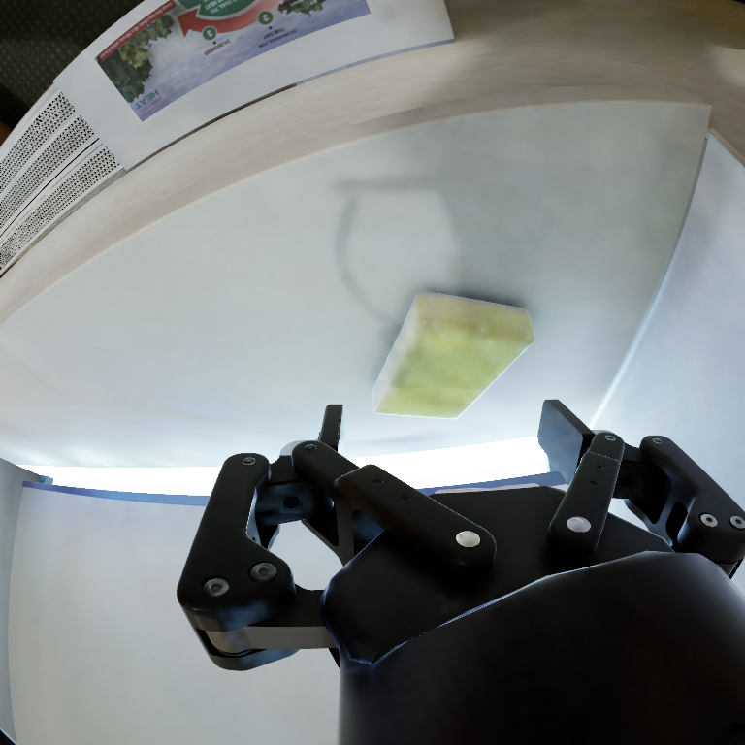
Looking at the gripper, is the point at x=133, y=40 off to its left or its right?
left
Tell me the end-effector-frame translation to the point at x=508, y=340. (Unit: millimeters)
right: 40 millimetres, up: 26 millimetres, forward: 30 millimetres
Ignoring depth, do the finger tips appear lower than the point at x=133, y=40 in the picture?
yes
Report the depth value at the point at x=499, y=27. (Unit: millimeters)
about 202 millimetres
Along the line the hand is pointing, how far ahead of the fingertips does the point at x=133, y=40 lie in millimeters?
about 81 millimetres
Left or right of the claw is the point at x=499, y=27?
right
